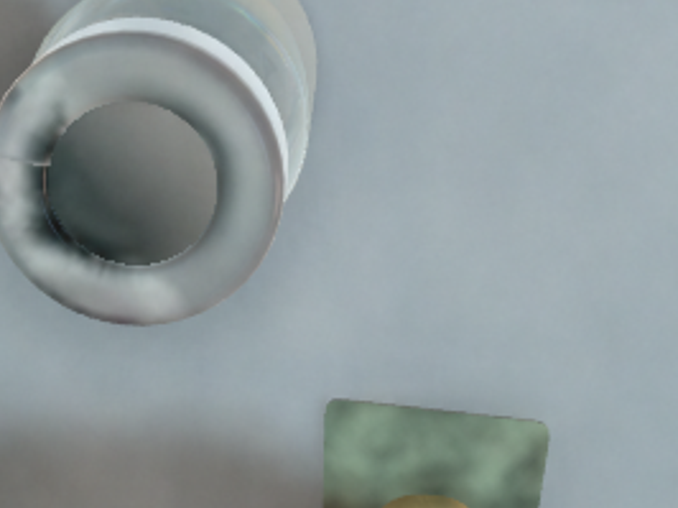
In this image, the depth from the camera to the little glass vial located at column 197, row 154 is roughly 7.9 centimetres.
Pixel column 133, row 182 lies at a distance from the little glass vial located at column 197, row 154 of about 0.3 centimetres.
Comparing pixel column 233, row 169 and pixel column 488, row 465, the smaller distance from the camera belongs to pixel column 233, row 169.
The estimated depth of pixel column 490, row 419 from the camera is 11.8 centimetres.
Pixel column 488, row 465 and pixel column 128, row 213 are 4.8 centimetres apart.
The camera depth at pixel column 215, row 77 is 7.7 centimetres.
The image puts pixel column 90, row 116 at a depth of 7.8 centimetres.
